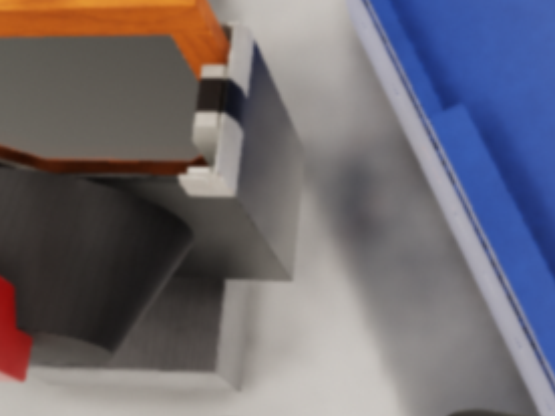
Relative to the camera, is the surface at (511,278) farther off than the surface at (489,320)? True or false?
False.
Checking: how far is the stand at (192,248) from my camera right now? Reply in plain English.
That's 36.5 centimetres.
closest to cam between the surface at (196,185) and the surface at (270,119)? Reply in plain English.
Pretty sure it's the surface at (196,185).
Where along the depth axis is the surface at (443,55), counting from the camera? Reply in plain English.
Depth: 37.9 centimetres.
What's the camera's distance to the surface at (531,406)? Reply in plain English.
40.5 centimetres.
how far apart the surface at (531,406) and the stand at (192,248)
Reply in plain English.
Approximately 14.5 centimetres.
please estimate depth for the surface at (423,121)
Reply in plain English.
That's 37.2 centimetres.
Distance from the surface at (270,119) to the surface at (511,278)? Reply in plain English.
About 9.2 centimetres.
